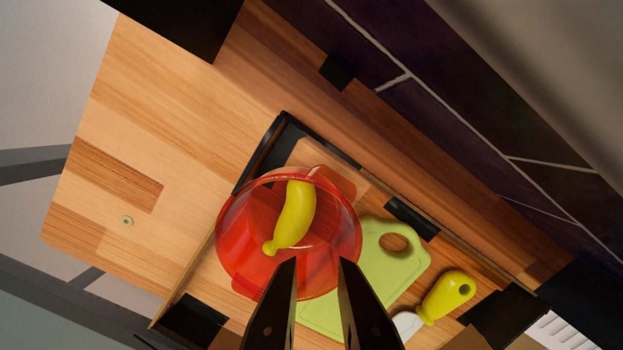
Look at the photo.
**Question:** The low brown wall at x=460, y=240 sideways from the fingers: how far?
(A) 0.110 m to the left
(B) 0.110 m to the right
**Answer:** B

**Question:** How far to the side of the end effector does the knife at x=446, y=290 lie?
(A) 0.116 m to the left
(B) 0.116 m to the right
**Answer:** B

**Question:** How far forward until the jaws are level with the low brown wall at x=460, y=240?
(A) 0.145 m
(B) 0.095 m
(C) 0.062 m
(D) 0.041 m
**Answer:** D

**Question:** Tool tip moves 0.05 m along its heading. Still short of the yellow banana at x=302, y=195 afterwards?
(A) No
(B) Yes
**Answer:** A

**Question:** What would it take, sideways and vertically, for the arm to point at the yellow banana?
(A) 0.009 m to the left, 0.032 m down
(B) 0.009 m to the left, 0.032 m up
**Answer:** B

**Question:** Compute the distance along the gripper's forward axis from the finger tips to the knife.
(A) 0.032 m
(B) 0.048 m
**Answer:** B

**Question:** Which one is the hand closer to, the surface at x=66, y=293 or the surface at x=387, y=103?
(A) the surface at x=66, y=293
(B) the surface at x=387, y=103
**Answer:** B

